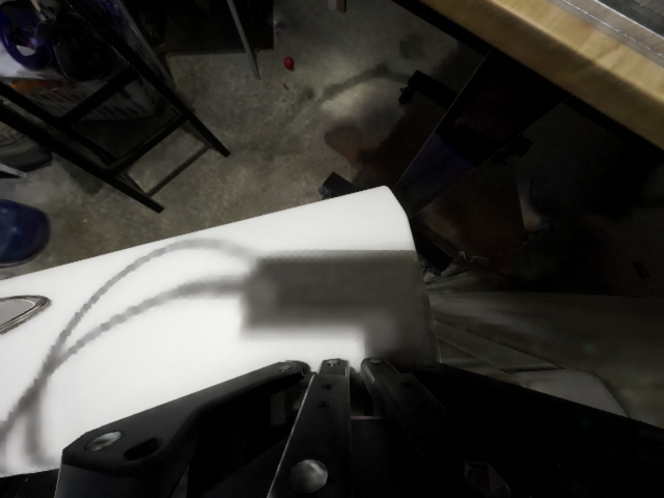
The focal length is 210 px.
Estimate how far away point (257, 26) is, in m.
1.18
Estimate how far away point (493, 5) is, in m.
0.21
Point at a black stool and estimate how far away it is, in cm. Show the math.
Pixel: (43, 137)
Edge pixels: (62, 157), (153, 71)
Span in the image = sqrt((153 - 62)**2 + (157 - 71)**2) = 125 px
True span ~ 38.4 cm
Depth = focal length * true span / span in the image = 210 * 38.4 / 125 = 64.5 cm
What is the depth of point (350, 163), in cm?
106.5
